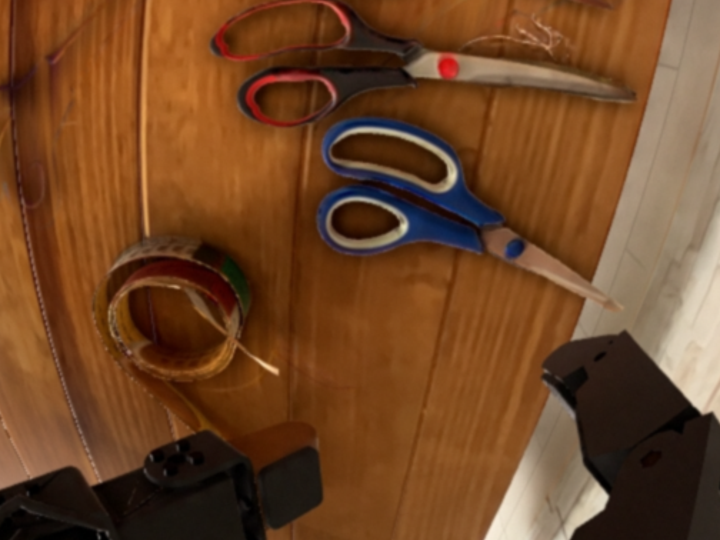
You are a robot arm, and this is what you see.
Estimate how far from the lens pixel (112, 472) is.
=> 38.6 centimetres
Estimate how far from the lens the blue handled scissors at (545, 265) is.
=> 27.0 centimetres
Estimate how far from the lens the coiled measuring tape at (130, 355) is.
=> 29.3 centimetres
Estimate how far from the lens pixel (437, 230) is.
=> 25.7 centimetres
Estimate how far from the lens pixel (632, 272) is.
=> 39.3 centimetres
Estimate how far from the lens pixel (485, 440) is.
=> 35.1 centimetres
